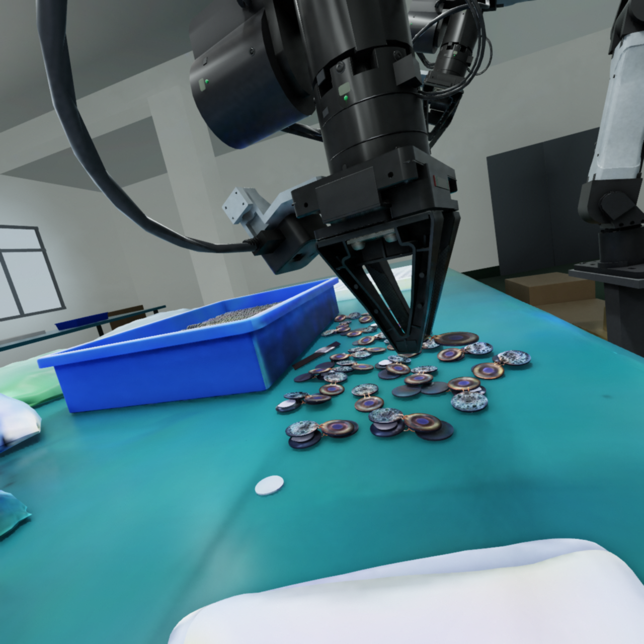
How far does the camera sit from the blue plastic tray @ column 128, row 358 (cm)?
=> 39.8 cm
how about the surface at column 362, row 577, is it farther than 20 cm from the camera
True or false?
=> false
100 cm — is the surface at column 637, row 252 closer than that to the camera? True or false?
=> true
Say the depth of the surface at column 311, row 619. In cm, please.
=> 11.2 cm
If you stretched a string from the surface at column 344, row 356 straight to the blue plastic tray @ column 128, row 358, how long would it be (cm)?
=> 25.6 cm
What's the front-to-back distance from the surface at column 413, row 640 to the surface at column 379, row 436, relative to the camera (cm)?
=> 13.0 cm
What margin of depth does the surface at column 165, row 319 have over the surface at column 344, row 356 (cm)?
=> 22.6 cm
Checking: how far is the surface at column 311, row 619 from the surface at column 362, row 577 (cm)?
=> 2.5 cm
